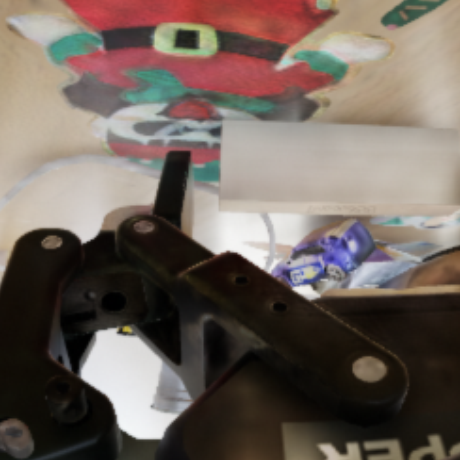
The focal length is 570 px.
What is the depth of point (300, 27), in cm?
12.4
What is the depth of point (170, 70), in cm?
14.4
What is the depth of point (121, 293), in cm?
11.2
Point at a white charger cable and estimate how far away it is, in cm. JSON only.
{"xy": [68, 161], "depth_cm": 20.4}
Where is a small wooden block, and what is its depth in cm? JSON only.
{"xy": [361, 172], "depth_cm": 16.8}
